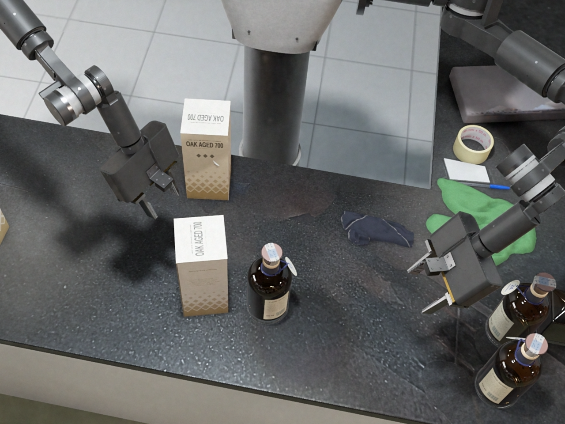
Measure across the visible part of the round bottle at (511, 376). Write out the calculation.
Real size ~ 9.0 cm
Endpoints: (490, 358), (527, 389)
Size in pixels = sqrt((527 - 490)**2 + (389 - 358)**2) = 48 px
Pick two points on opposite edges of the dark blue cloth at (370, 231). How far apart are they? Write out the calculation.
Real size ~ 17.2 cm
Endpoints: (342, 225), (413, 240)
Size in pixels = sqrt((413 - 342)**2 + (240 - 225)**2) = 73 px
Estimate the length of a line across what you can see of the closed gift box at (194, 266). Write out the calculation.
Real size ~ 9.8 cm
Endpoints: (176, 268), (227, 264)
Size in pixels = sqrt((227 - 176)**2 + (268 - 264)**2) = 51 px
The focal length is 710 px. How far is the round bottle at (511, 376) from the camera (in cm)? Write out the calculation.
Depth = focal length * real size / size in pixels = 710 * 9.0 / 48 = 133.1 cm
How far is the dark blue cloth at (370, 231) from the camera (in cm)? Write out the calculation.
Depth = focal length * real size / size in pixels = 710 * 17.2 / 73 = 167.3 cm
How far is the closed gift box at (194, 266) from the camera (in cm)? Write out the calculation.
Depth = focal length * real size / size in pixels = 710 * 9.8 / 51 = 136.4 cm
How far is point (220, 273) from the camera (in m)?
1.41
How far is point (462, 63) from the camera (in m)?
2.03
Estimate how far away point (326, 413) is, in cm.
197.8
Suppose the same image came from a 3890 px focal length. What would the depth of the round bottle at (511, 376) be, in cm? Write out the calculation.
Depth = focal length * real size / size in pixels = 3890 * 9.0 / 48 = 729.4 cm
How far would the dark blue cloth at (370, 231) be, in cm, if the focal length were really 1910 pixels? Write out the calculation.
Depth = focal length * real size / size in pixels = 1910 * 17.2 / 73 = 450.0 cm
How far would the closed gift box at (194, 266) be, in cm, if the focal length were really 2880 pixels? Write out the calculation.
Depth = focal length * real size / size in pixels = 2880 * 9.8 / 51 = 553.4 cm
